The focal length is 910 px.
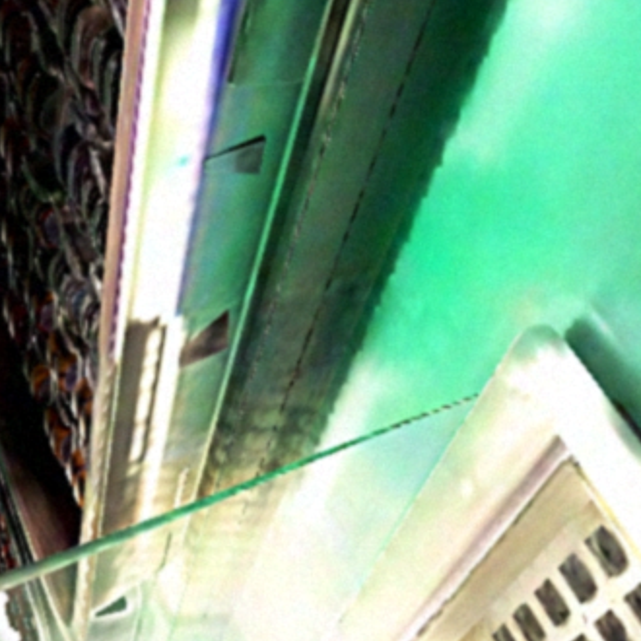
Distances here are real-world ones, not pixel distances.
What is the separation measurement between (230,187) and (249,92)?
34mm

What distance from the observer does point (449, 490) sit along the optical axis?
272 mm

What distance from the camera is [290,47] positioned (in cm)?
21.5

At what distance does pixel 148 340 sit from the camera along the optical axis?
11.35 inches

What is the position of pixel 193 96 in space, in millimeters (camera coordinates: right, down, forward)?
(-30, -54, 216)

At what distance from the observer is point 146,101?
190 mm

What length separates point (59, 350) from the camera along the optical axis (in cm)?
44.4

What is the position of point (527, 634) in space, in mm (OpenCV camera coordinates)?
(66, 99, 292)

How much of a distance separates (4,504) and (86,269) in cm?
21.7

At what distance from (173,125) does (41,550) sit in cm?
33.4

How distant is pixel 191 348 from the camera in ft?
1.009

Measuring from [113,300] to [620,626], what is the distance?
16.4 centimetres

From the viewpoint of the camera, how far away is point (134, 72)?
188 mm

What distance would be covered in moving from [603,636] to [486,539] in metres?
0.046

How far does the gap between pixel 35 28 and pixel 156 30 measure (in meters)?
0.209

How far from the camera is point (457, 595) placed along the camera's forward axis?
295mm

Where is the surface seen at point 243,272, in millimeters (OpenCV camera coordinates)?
(-24, -16, 292)

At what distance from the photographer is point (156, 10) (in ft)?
0.569
